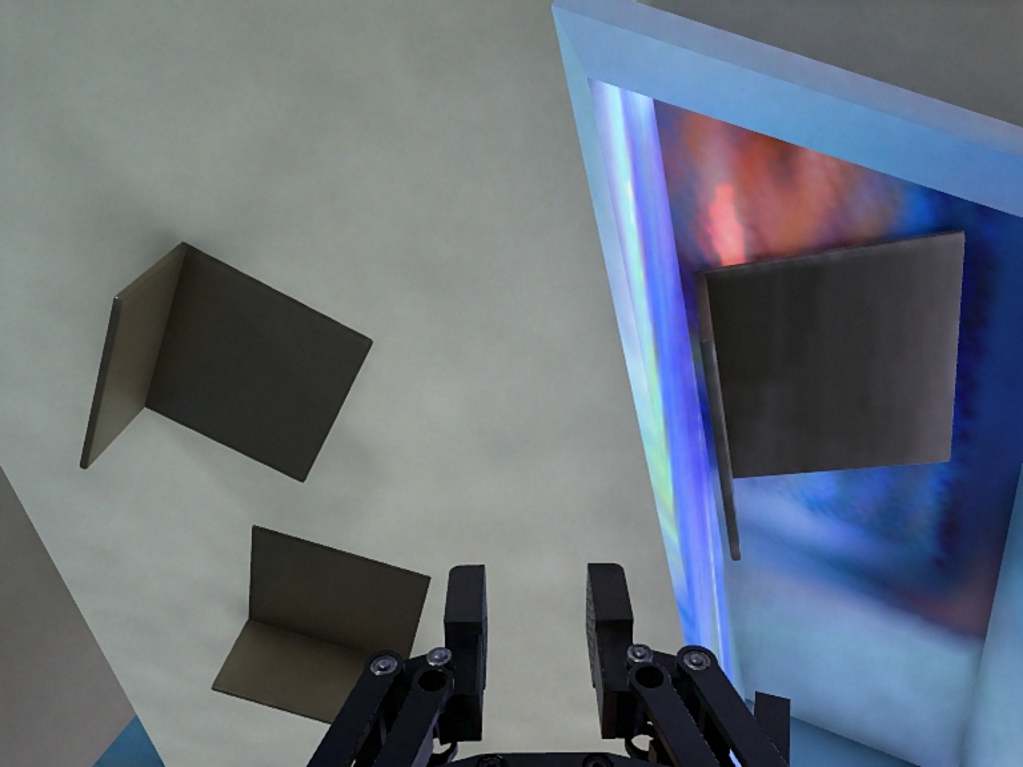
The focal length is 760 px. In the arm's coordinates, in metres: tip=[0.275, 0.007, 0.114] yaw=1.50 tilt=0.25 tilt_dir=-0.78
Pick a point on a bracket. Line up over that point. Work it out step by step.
Bracket: at (223, 346)
Where the gripper would land: (578, 356)
Offset right in the picture ≈ -0.126 m
Offset up in the picture ≈ -0.007 m
Picture right, in the arm's axes = (cos(yaw), sin(yaw)) = (cos(1.50), sin(1.50)) = (0.071, 0.997)
Picture up, in the arm's axes = (-sin(yaw), cos(yaw)) = (-0.997, 0.071)
Move = offset right · picture right + offset up · picture up = -0.126 · (0.071, 0.997) + (-0.007) · (-0.997, 0.071) = (-0.002, -0.126) m
New position = tip + move = (0.275, 0.007) + (-0.002, -0.126) = (0.273, -0.119) m
Length of the move = √((-0.002)² + (-0.126)²) = 0.126 m
Lined up before the move (within 0.02 m)? 0.126 ≥ 0.02, so no
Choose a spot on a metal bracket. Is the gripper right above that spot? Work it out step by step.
Metal bracket: at (279, 647)
Where the gripper would land: (578, 356)
Offset right in the picture ≈ -0.134 m
Offset up in the picture ≈ -0.168 m
Picture right, in the arm's axes = (cos(yaw), sin(yaw)) = (cos(1.50), sin(1.50)) = (0.071, 0.997)
Picture up, in the arm's axes = (-sin(yaw), cos(yaw)) = (-0.997, 0.071)
Move = offset right · picture right + offset up · picture up = -0.134 · (0.071, 0.997) + (-0.168) · (-0.997, 0.071) = (0.158, -0.146) m
New position = tip + move = (0.275, 0.007) + (0.158, -0.146) = (0.433, -0.139) m
Length of the move = √(0.158² + (-0.146)²) = 0.215 m
Lined up (within 0.02 m)? 0.215 ≥ 0.02, so no
